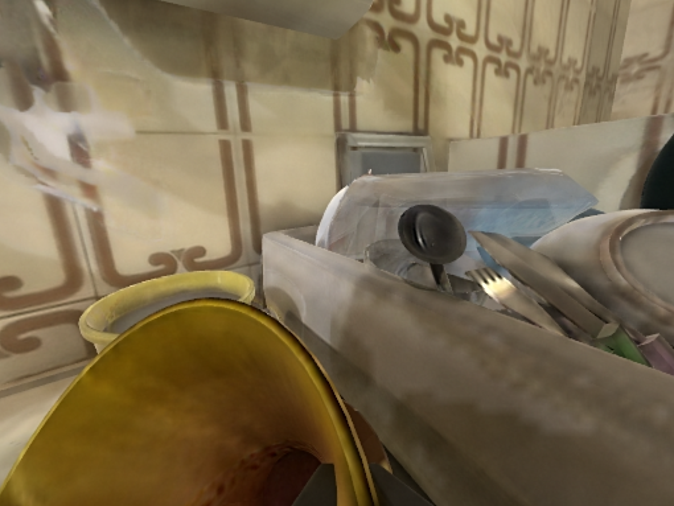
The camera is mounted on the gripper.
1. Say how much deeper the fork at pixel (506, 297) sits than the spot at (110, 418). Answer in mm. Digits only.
40
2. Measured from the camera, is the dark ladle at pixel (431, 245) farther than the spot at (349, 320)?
no
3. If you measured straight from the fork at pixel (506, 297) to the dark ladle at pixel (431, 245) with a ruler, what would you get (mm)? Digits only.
41
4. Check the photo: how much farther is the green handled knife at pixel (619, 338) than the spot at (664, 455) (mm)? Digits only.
36
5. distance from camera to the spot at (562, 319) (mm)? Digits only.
159
